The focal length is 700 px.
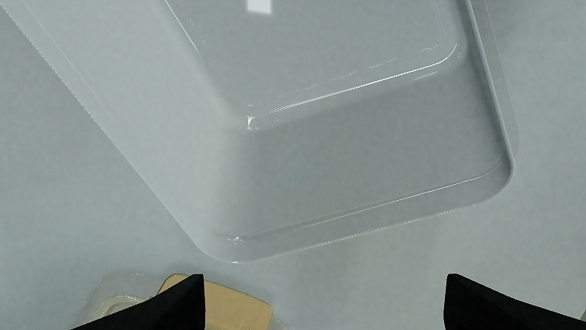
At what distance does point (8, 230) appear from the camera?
336 mm

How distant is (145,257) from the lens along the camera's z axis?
1.147 ft

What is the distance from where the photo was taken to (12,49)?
10.30 inches

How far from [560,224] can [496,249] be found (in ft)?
0.11

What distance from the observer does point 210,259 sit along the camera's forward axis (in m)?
0.35

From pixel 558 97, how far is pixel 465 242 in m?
0.09

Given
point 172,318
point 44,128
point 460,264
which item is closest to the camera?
point 172,318

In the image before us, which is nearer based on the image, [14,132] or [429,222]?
[14,132]

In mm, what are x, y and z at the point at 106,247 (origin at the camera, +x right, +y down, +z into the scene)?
(-92, 41, 344)

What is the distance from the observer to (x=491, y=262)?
349 millimetres

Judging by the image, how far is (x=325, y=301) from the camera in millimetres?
374

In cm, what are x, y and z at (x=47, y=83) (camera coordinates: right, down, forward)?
(-9.6, -3.2, 27.3)

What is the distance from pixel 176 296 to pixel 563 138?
19.7cm

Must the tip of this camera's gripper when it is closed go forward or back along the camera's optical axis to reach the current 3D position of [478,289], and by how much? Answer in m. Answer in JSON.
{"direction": "back", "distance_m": 0.025}

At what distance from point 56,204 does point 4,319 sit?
110 mm

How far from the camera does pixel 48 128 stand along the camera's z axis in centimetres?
28.9

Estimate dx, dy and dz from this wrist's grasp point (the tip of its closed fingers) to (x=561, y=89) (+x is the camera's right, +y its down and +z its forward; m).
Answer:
(0.096, -0.065, 0.083)

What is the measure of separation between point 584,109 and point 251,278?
7.09 inches

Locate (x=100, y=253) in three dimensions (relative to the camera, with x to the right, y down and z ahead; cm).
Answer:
(-9.6, 4.4, 34.8)

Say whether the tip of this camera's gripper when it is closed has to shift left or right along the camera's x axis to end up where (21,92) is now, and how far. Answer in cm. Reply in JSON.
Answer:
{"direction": "left", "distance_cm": 11.6}

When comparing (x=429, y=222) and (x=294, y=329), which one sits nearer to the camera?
(x=429, y=222)

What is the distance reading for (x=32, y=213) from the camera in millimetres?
327

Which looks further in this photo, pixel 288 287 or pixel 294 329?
pixel 294 329

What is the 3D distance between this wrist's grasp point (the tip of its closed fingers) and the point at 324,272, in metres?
0.17

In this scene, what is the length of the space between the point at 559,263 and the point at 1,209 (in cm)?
27.3

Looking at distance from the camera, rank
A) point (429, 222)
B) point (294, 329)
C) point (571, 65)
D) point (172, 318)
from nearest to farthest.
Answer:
point (172, 318) < point (571, 65) < point (429, 222) < point (294, 329)

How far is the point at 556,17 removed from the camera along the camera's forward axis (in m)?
0.25
